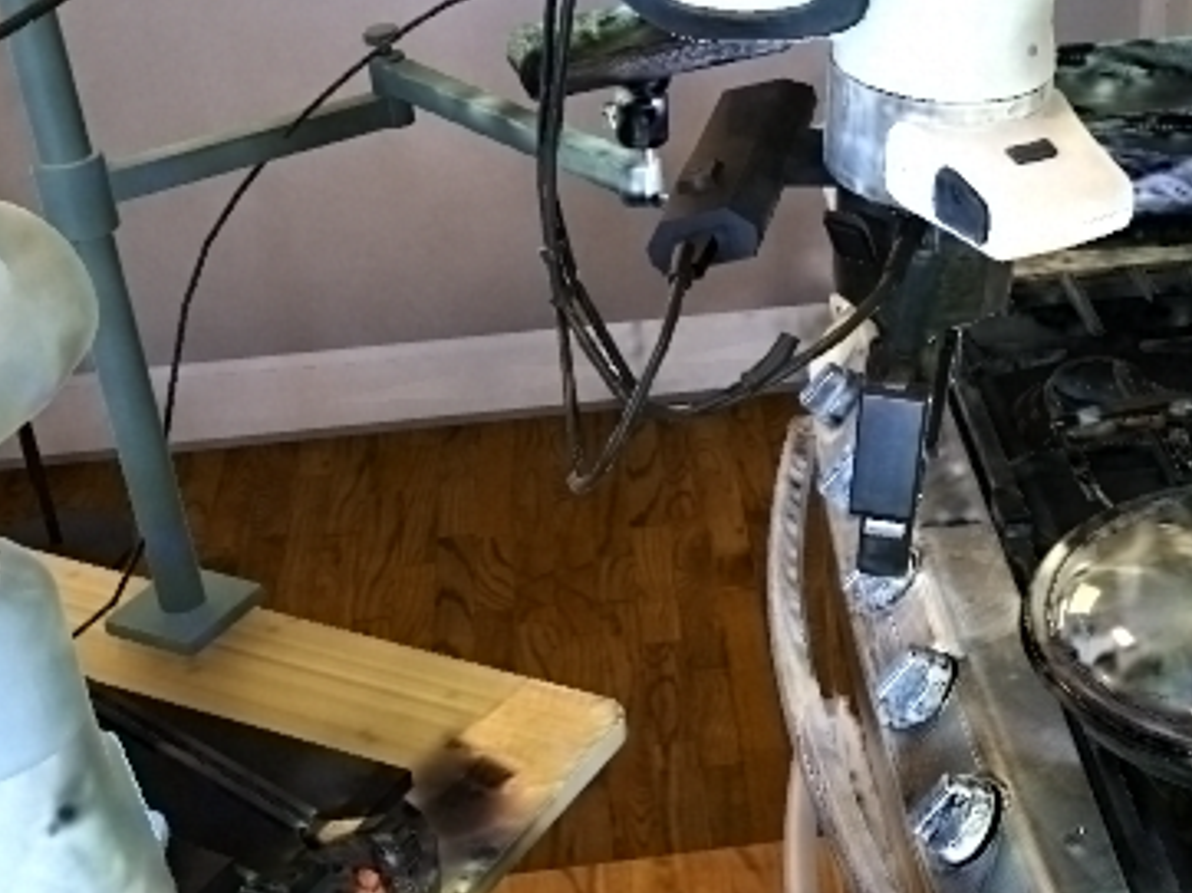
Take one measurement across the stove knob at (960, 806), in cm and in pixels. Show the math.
Physical size ≈ 4.8 cm
Endpoints: (929, 849), (980, 781)
Apparent size = √((980 − 929)² + (849 − 781)²) = 85 px
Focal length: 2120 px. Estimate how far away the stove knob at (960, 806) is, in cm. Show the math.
Depth = focal length × physical size ÷ apparent size = 2120 × 4.8 ÷ 85 = 119.7 cm
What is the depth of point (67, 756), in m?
1.054
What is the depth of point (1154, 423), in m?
1.309
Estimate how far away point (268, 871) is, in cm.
122.4
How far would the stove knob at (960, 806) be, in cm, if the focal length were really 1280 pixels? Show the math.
Depth = focal length × physical size ÷ apparent size = 1280 × 4.8 ÷ 85 = 72.3 cm
